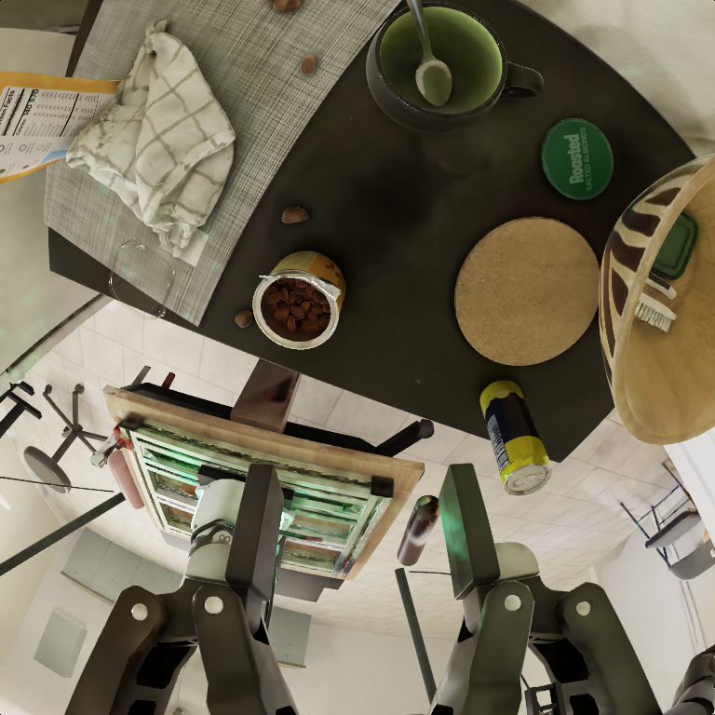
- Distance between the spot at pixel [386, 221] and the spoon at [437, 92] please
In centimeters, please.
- 13.9 centimeters
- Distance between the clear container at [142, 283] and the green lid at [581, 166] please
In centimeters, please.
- 52.8 centimeters
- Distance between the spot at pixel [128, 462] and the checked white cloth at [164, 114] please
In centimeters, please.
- 71.7 centimeters
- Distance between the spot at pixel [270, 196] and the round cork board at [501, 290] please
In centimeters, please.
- 26.3 centimeters
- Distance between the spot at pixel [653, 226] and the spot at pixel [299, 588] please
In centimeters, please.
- 136.0 centimeters
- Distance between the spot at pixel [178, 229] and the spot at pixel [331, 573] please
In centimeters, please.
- 82.0 centimeters
